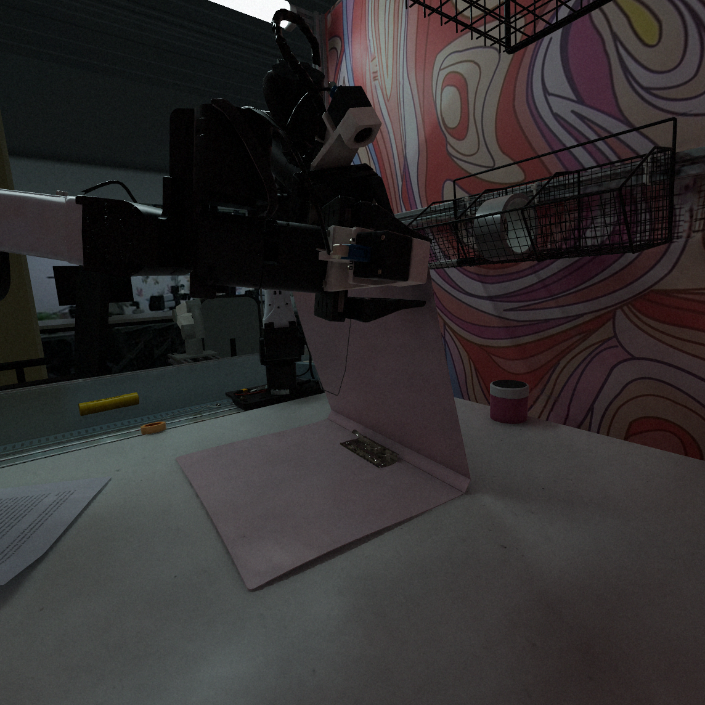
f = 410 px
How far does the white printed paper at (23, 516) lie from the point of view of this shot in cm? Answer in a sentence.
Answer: The camera sees the white printed paper at (23, 516) at a depth of 43.6 centimeters.
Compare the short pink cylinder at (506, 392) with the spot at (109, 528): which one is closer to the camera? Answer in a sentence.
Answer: Out of the short pink cylinder at (506, 392) and the spot at (109, 528), closest to the camera is the spot at (109, 528).
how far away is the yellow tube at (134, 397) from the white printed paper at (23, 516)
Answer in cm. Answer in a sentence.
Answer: The white printed paper at (23, 516) and the yellow tube at (134, 397) are 41.6 centimeters apart.
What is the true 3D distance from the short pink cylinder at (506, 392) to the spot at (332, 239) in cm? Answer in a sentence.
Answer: As the crow flies, the short pink cylinder at (506, 392) to the spot at (332, 239) is 44.0 centimeters.
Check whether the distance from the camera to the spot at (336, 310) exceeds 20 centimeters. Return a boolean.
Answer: True
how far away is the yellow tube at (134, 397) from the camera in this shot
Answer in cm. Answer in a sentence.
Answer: From where the picture was taken, the yellow tube at (134, 397) is about 83.3 centimeters away.
